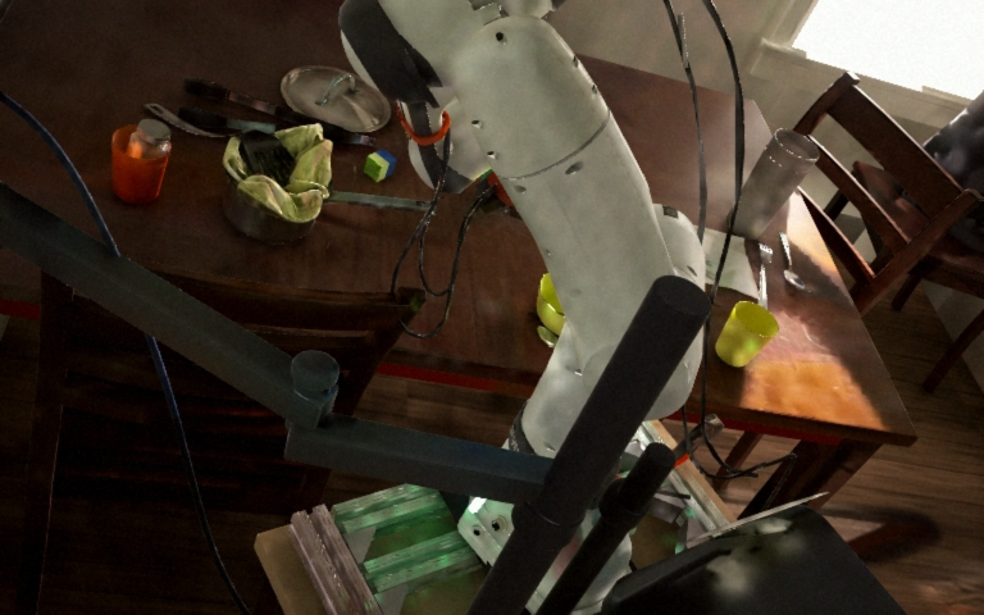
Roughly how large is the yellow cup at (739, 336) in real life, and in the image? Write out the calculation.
True size: about 10.3 cm
Opposite edges: (720, 356), (766, 310)
Apparent size = sqrt((766 - 720)^2 + (356 - 310)^2) = 65 px
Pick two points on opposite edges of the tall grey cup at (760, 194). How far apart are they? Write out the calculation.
True size: about 8.0 cm
Opposite edges: (744, 184), (781, 208)
Apparent size = sqrt((781 - 744)^2 + (208 - 184)^2) = 44 px
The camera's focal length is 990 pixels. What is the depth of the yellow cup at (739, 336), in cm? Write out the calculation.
Distance from the camera = focal length * true size / apparent size = 990 * 10.3 / 65 = 156.9 cm
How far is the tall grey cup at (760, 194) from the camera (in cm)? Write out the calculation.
Distance from the camera = focal length * true size / apparent size = 990 * 8.0 / 44 = 180.0 cm
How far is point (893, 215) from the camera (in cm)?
280.4
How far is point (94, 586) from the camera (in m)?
1.762
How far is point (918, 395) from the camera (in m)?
3.029
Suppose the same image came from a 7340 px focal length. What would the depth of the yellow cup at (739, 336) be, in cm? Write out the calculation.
Distance from the camera = focal length * true size / apparent size = 7340 * 10.3 / 65 = 1163.1 cm
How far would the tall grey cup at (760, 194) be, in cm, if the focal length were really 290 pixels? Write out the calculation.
Distance from the camera = focal length * true size / apparent size = 290 * 8.0 / 44 = 52.7 cm
